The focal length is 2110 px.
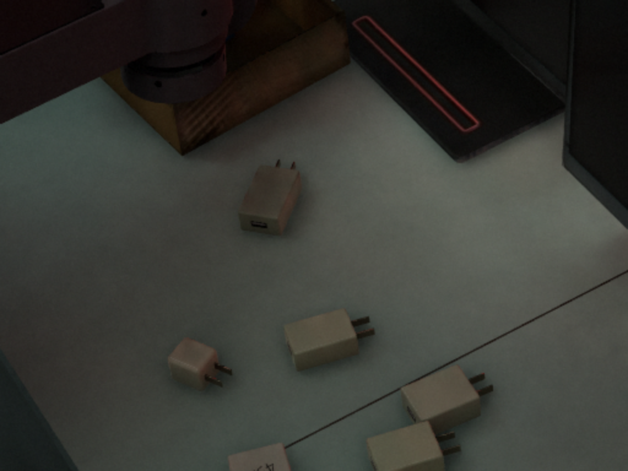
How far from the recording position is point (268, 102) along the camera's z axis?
1736mm

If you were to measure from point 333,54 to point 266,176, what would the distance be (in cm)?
15.1

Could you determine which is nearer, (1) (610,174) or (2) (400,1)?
(1) (610,174)

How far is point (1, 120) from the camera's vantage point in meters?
1.206

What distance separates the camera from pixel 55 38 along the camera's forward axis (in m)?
1.199

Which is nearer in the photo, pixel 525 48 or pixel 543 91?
pixel 525 48

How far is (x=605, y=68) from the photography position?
140.2cm

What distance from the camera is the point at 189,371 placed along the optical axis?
4.987 ft

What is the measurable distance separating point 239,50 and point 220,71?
50.2 centimetres

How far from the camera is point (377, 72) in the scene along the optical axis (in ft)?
5.739

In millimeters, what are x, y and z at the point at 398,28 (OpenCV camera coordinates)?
(71, -175, 1786)

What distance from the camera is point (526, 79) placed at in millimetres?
1724

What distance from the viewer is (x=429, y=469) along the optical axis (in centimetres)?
144.7

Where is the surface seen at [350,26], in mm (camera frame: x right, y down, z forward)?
(31, -178, 1795)

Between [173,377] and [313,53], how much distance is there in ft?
1.104

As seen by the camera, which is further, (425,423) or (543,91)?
(543,91)

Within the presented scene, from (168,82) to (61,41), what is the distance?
9.4cm
